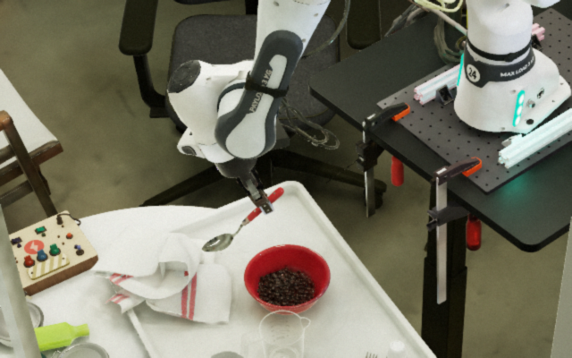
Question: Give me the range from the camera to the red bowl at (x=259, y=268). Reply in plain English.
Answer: About 8.3 ft.

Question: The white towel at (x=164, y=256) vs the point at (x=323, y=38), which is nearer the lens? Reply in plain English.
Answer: Pretty sure it's the white towel at (x=164, y=256).

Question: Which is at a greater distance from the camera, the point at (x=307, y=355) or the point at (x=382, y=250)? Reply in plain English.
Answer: The point at (x=382, y=250) lies farther out.

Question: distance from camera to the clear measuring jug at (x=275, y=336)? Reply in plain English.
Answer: 7.9 ft, roughly.

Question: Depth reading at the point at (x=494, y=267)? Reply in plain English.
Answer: The depth is 11.6 ft.

